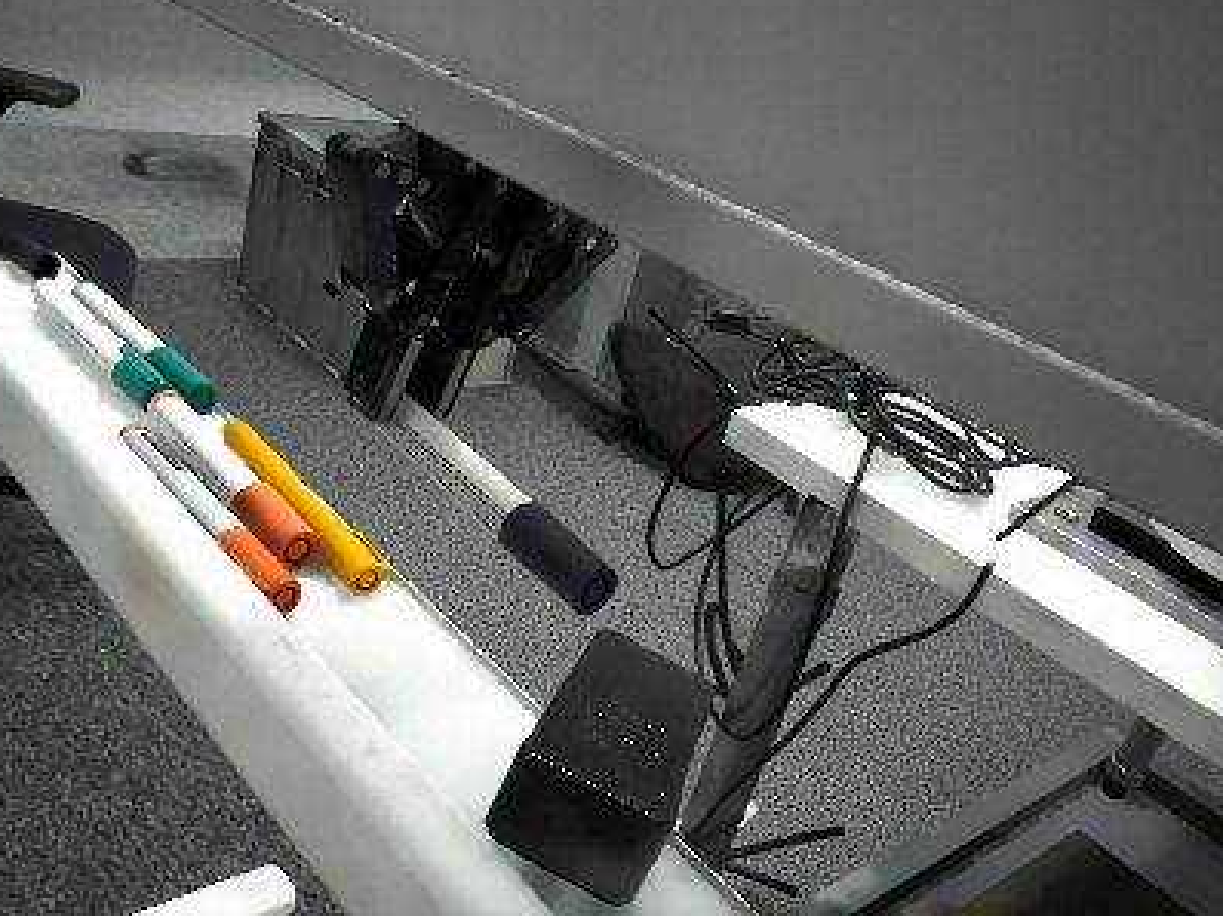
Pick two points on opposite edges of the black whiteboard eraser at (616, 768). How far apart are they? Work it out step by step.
True span ≈ 4.9 cm
Edge pixels: (535, 728), (681, 801)
Span in pixels = √((681 − 535)² + (801 − 728)²) = 163 px
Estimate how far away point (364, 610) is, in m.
0.507
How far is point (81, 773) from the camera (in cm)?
146.1
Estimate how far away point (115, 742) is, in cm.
151.9
